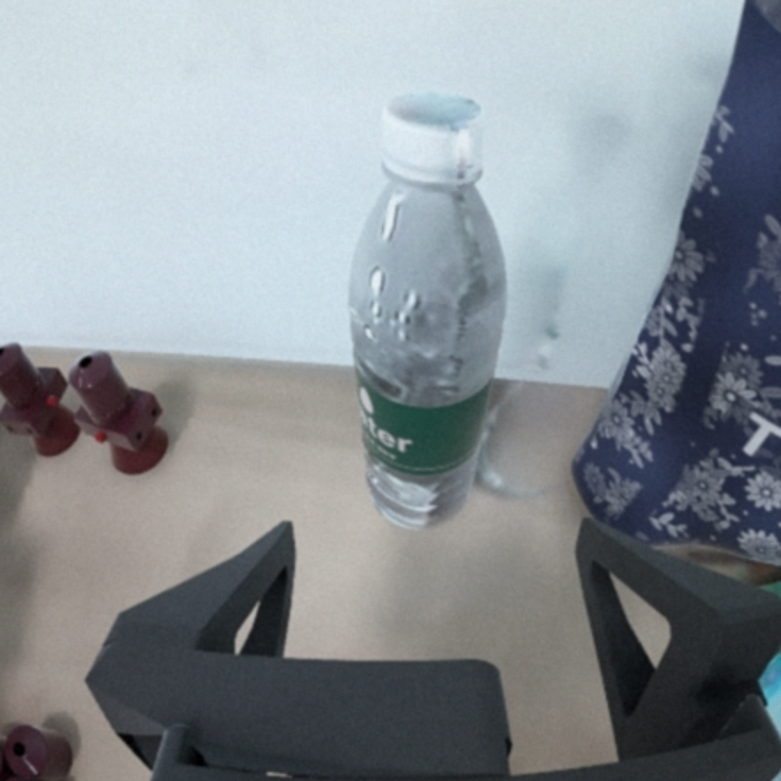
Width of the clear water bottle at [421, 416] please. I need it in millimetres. 56
